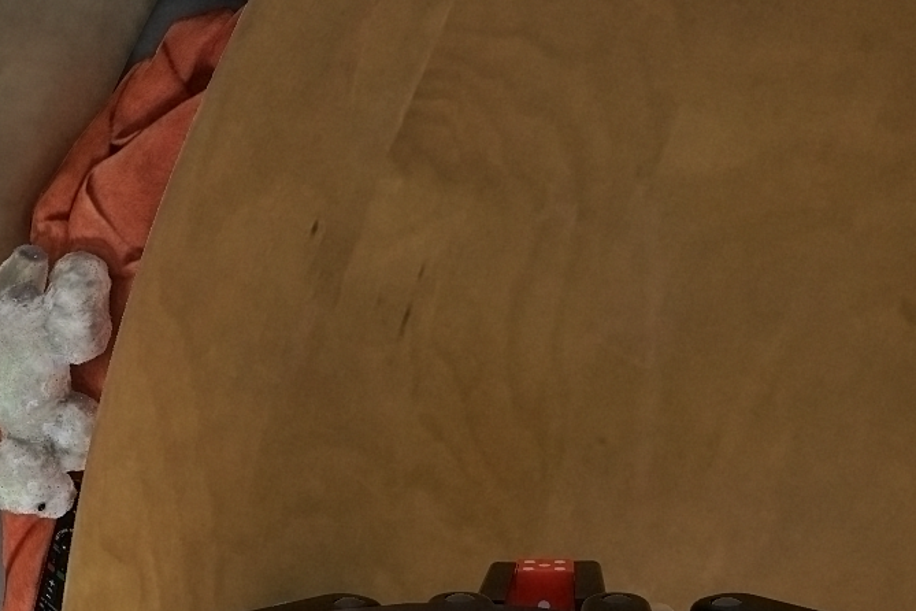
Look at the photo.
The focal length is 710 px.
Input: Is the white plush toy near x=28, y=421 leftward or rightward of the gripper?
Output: left
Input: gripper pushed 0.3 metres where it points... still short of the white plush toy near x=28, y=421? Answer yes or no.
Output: no
